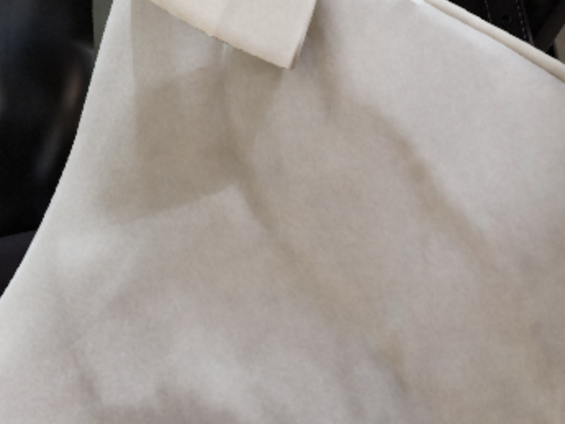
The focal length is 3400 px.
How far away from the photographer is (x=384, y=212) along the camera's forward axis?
1100 millimetres

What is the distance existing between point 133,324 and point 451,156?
0.17 meters

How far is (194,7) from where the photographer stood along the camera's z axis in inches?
44.43

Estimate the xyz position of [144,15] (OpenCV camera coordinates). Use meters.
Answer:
(-0.049, -0.070, 1.211)

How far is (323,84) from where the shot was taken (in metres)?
1.11

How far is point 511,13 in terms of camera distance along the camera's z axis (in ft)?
3.77

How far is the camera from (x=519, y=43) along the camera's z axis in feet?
3.50

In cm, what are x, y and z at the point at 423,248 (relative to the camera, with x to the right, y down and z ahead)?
(4.5, 1.2, 108.9)

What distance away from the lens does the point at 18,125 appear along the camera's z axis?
3.07 metres

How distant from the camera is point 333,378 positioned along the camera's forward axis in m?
1.13

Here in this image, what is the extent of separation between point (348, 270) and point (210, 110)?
0.09 meters

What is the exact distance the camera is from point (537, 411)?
3.467 ft

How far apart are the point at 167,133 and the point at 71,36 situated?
6.349 ft

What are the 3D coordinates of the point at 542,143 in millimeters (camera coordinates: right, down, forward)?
(81, -21, 1057)

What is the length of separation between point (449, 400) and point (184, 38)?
179mm

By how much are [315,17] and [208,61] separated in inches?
2.71

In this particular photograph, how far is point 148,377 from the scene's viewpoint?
118.2cm
